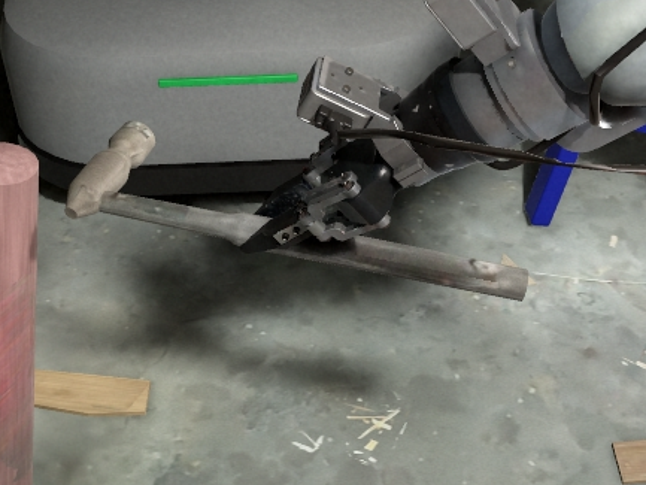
For the point at (182, 75) and the hammer @ (106, 169), how much farther from the camera is the first in cm? 44.2
Check whether the distance from the camera to the point at (455, 257) is below 100 cm. yep
From where the camera stands, is the point at (93, 133) or the point at (318, 118) closer? point at (318, 118)
